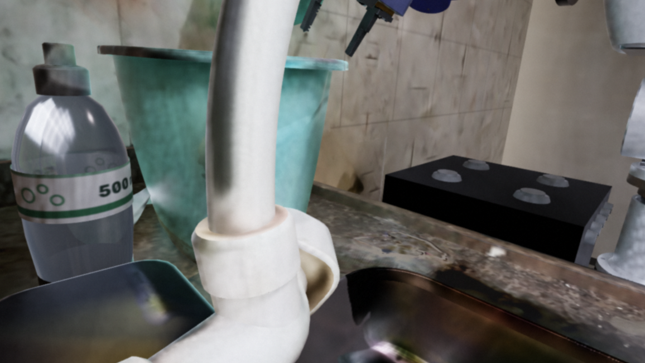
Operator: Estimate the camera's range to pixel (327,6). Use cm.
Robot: 106.4 cm
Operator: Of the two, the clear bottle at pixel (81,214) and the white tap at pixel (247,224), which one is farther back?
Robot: the clear bottle
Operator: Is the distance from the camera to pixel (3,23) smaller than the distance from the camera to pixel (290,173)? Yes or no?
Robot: no
